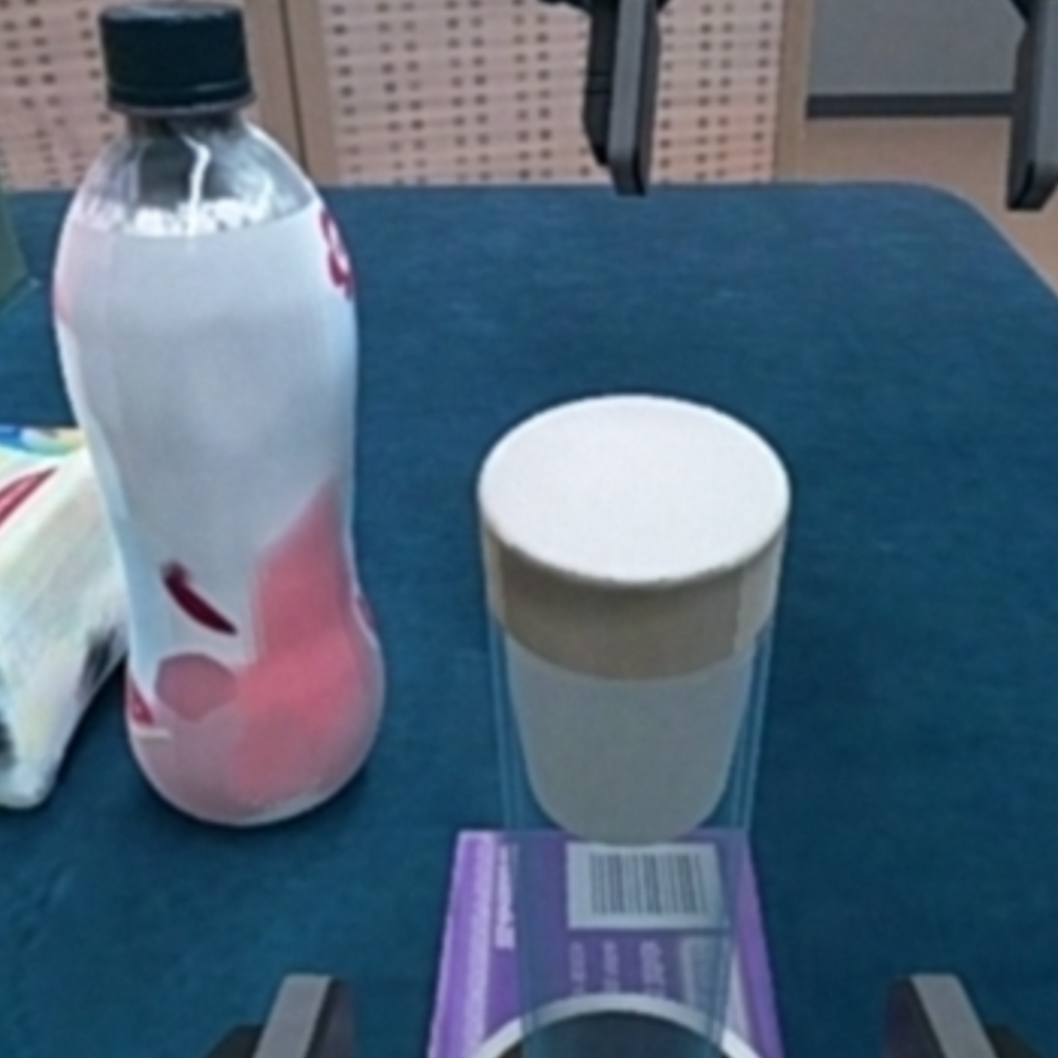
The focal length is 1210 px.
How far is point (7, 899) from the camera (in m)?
0.32
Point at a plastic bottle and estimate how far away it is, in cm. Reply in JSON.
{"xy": [201, 331], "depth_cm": 25.8}
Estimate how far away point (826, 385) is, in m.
0.58
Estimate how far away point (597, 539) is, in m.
0.08
